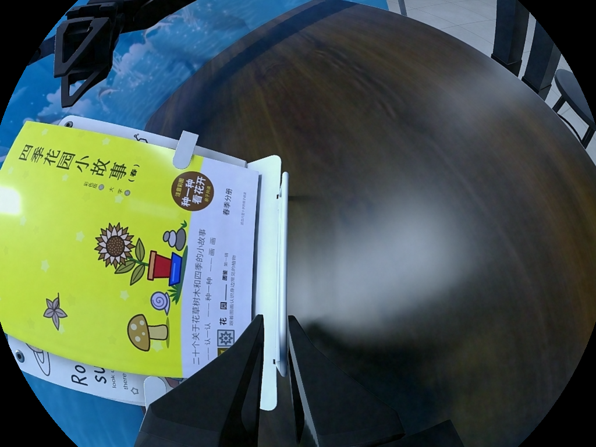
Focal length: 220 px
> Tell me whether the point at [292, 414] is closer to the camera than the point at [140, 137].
Yes
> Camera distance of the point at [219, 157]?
~18 centimeters
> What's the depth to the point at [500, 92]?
~11 centimeters
